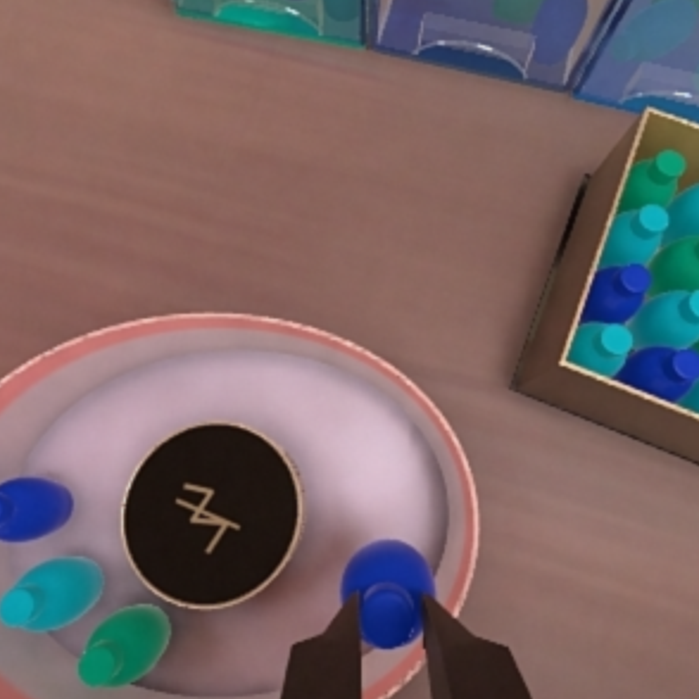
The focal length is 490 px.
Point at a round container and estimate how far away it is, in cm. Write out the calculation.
Location: (186, 493)
Opposite edges: (144, 582), (280, 446)
Size in the image = √((280 − 144)² + (582 − 446)²) = 192 px
Physical size ≈ 7.4 cm
Distance from the camera = focal length × physical size / size in the image = 490 × 7.4 / 192 = 18.9 cm
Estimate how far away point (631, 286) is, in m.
0.20
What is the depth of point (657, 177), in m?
0.22
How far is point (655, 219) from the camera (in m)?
0.21
